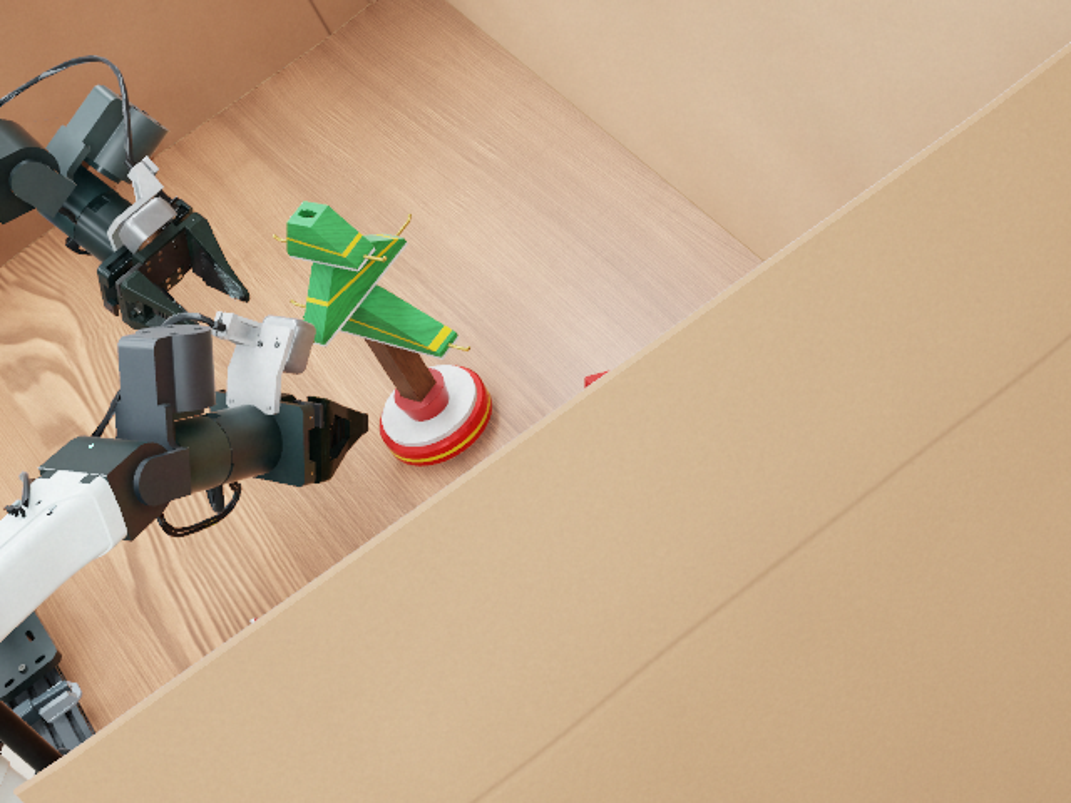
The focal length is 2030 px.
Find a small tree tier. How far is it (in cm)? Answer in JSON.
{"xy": [313, 236], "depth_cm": 174.7}
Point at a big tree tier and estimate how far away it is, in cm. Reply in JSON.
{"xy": [417, 333], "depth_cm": 179.3}
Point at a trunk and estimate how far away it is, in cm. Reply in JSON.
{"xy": [409, 365], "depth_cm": 187.1}
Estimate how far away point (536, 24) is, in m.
2.104
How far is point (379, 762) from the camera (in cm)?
82.5
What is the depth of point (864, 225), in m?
0.816
